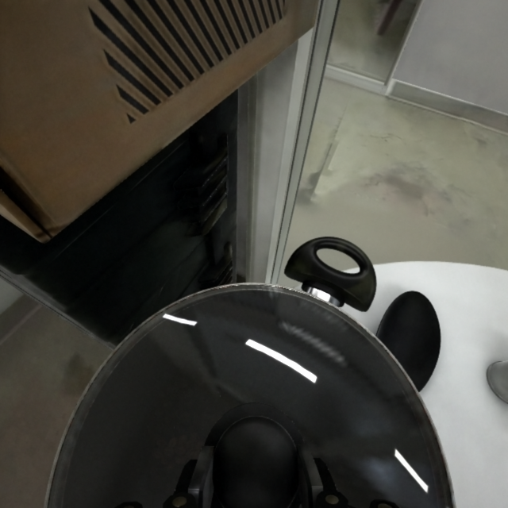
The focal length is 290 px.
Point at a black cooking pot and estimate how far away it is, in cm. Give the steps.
Location: (349, 290)
Endpoints: (294, 251), (376, 289)
Size in pixels = √((376 − 294)² + (289 − 251)²) = 90 px
Actual size ≈ 7.9 cm
Depth = focal length × actual size ÷ size in pixels = 290 × 7.9 ÷ 90 = 25.5 cm
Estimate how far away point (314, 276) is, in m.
0.257
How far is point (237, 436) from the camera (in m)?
0.150
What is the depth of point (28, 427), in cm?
89.6
